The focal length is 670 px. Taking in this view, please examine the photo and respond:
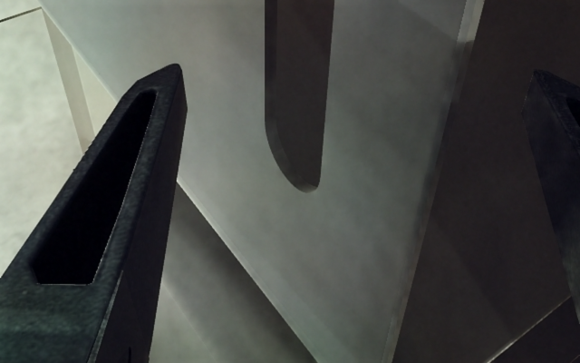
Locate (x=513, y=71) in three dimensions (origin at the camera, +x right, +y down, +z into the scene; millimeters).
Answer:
(108, -53, 325)

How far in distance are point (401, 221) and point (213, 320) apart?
254 millimetres

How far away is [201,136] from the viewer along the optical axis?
0.647 ft

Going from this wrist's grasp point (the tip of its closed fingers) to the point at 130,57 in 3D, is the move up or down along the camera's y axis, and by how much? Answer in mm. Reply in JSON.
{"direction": "up", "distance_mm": 26}

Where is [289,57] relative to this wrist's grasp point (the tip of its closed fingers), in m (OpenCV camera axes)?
(-0.011, -0.044, 0.201)

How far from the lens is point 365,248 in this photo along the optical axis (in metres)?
0.139

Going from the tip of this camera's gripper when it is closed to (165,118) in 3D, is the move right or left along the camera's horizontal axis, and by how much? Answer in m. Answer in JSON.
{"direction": "left", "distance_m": 0.031}

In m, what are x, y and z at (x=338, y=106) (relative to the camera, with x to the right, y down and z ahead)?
(0.009, -0.014, 0.126)

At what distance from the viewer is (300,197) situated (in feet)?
0.513

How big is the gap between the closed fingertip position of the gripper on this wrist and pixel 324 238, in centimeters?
4.1

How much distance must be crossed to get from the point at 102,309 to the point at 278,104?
0.749ft

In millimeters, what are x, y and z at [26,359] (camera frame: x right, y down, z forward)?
(-28, 19, 73)

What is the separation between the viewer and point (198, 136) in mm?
200

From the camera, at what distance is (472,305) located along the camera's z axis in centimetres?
23.2

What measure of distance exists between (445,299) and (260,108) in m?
0.114

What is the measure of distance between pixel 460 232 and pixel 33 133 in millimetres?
330

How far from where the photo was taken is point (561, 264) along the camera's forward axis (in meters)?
0.246

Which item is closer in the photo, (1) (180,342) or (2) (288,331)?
(2) (288,331)

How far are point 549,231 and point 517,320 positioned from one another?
45mm

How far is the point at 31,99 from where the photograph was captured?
1.487 ft

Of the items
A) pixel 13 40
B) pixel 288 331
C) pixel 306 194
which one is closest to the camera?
pixel 306 194

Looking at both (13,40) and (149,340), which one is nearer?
(149,340)

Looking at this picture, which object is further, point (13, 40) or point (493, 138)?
point (13, 40)

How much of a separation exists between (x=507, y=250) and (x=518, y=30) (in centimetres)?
14.9

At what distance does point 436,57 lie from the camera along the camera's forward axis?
0.322 feet

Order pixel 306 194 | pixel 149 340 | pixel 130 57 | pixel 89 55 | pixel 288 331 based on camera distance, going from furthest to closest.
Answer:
pixel 288 331
pixel 89 55
pixel 130 57
pixel 306 194
pixel 149 340

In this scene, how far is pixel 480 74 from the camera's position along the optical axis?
1.057 feet
